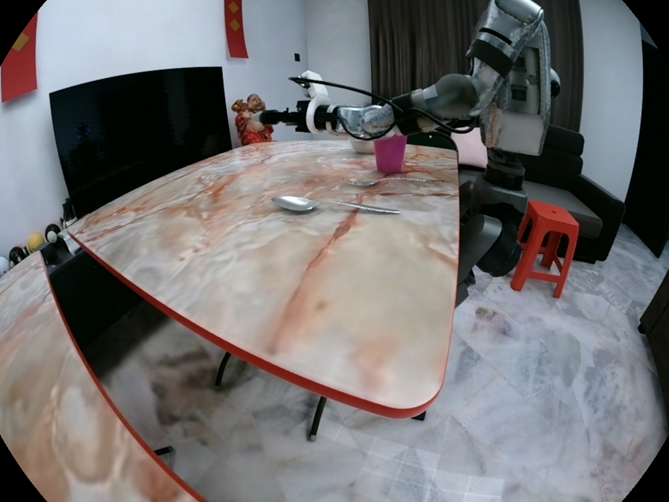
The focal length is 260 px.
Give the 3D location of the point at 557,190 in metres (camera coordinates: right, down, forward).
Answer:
(1.870, -0.509, 1.612)

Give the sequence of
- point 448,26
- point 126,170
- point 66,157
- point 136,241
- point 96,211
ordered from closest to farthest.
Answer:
point 136,241, point 96,211, point 66,157, point 126,170, point 448,26

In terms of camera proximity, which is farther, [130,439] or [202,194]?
[202,194]

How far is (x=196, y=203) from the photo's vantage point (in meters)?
0.447

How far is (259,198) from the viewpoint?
434 millimetres

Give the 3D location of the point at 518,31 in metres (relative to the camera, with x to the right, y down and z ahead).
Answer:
(0.248, -0.295, 0.203)

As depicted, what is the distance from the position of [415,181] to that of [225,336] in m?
0.429

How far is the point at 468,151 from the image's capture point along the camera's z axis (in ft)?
5.431

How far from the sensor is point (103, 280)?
76.3 cm

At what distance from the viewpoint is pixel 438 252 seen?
272 millimetres

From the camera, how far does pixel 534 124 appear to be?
0.323m

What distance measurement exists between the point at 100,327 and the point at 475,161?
2404 millimetres

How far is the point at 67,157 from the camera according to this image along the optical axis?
0.666 metres

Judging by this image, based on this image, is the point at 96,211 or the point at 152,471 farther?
the point at 96,211

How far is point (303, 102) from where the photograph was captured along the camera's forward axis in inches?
16.52

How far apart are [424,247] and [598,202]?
6.827ft

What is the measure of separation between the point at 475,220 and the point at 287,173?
0.401 m

